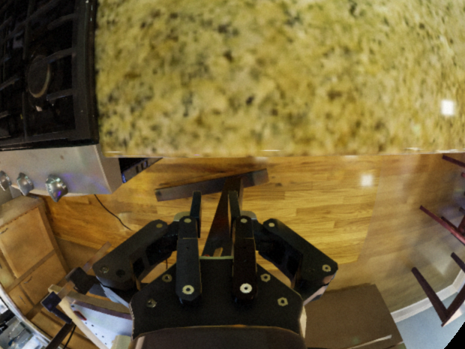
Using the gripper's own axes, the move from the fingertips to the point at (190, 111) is 2.6cm to the left, 6.5cm up and 8.3cm forward.
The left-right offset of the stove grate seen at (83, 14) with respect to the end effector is 18.3cm to the left.
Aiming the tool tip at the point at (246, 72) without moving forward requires 3.5cm to the right and 11.0cm up.
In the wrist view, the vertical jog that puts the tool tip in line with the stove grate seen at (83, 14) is 21.1cm up.
